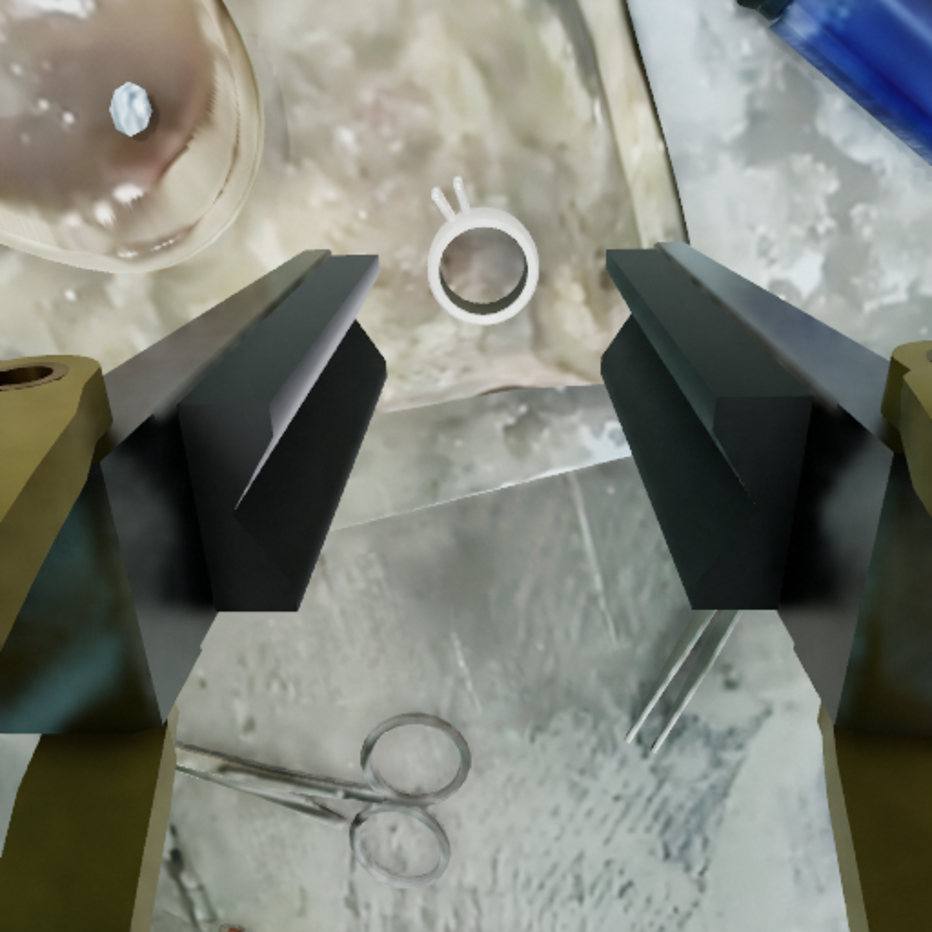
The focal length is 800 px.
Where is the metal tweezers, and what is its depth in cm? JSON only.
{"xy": [725, 619], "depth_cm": 21.7}
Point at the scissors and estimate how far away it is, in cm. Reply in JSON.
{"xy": [279, 787], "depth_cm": 23.8}
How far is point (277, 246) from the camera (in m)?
0.168
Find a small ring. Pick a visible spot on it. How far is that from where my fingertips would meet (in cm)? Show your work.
Where the fingertips would meet: pixel (492, 314), depth ≈ 12.8 cm
Small ring: pixel (479, 312), depth ≈ 16.6 cm
Ahead = object depth − fingertip depth = 16.6 − 12.8 = 3.8 cm
Right of the fingertips ≈ -0.1 cm
Down from the fingertips ≈ -0.8 cm
Total distance = √(ahead² + right² + down²) = √(3.8² + (-0.1)² + (-0.8)²) = 3.9 cm
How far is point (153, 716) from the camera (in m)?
0.060
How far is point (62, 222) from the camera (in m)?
0.161
